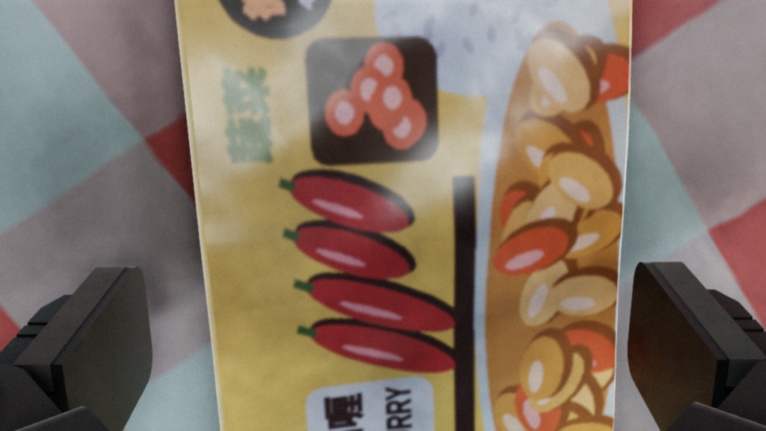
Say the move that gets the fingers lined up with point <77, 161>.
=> 5.7 cm to the left / 2.4 cm up.
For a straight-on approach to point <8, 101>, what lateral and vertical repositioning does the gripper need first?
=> 6.7 cm to the left / 3.5 cm up.
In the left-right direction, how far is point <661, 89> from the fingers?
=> 5.3 cm to the right.
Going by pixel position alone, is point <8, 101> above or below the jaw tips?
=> Above.
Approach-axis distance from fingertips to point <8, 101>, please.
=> 0.6 cm.
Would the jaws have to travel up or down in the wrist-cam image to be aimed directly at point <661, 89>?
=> Up.
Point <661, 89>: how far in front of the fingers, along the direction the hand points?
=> 2.3 cm.
